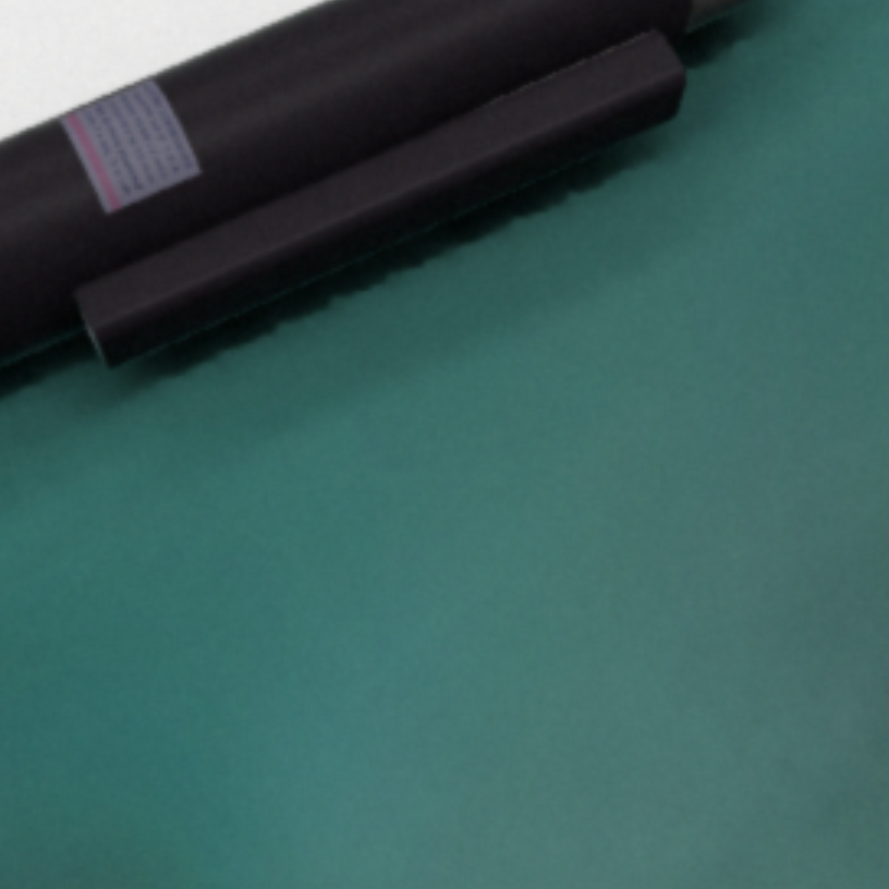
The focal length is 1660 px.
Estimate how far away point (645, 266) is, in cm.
29.7
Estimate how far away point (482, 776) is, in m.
0.271
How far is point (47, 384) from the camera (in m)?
0.294
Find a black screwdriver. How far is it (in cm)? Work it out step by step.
Pixel: (259, 184)
Edge pixels: (179, 62), (279, 294)
Apparent size = √((279 - 179)² + (294 - 62)²) = 253 px
Physical size ≈ 4.1 cm
Depth = focal length × physical size / apparent size = 1660 × 4.1 / 253 = 26.9 cm
